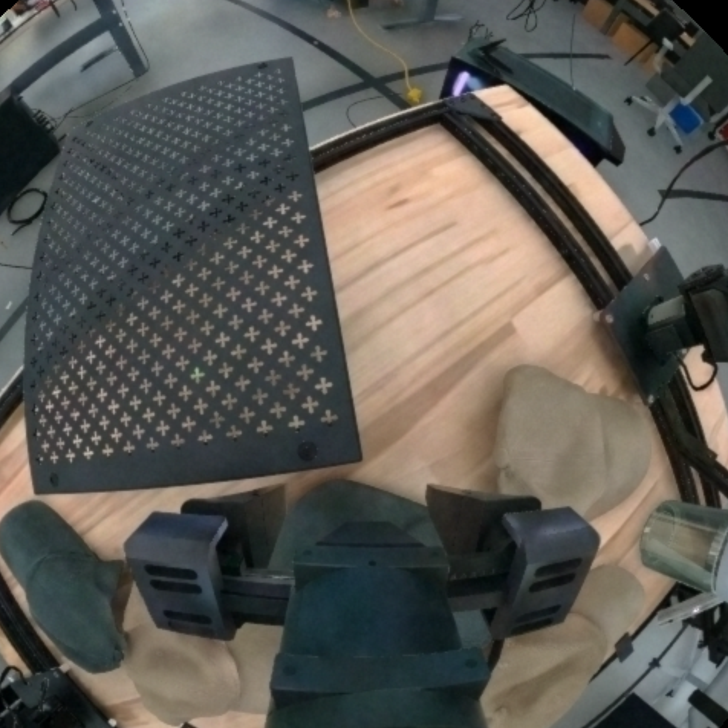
[request] Judging by depth only, is the black mesh shelf stand seen at column 224, row 461 nearer to the viewer than the spot at column 147, row 589?
[reply] No.
[request] Judging by depth only, is the spot at column 623, row 517 nearer to the viewer than the beige hat seen at column 534, row 445?
[reply] No.
[request] Judging by depth only, is the spot at column 312, row 519 nearer to the viewer than the spot at column 572, row 123?
[reply] Yes.
